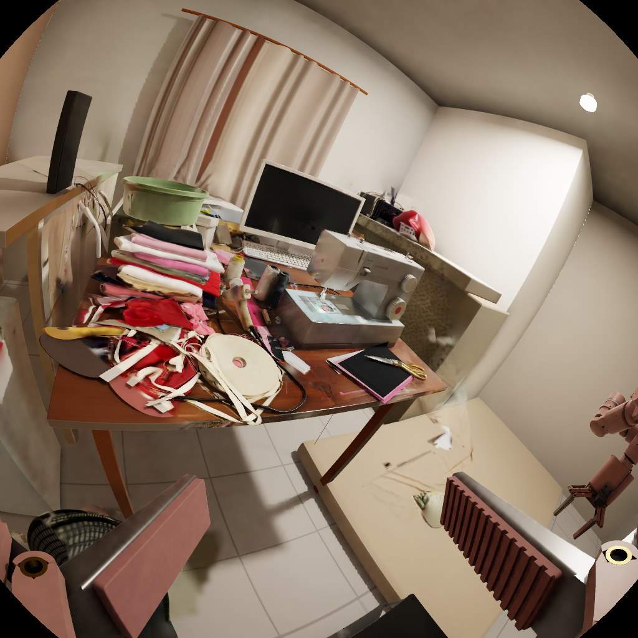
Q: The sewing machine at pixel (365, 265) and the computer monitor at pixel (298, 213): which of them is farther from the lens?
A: That's the computer monitor.
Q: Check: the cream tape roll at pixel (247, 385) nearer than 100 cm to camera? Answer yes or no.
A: Yes.
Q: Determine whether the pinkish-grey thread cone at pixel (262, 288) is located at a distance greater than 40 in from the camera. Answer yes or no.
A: No.
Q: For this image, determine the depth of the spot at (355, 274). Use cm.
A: Depth: 72.8 cm.
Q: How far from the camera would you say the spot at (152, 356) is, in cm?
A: That's 45.3 cm.
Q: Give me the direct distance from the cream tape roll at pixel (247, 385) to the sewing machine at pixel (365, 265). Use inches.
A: Around 16.8 in.
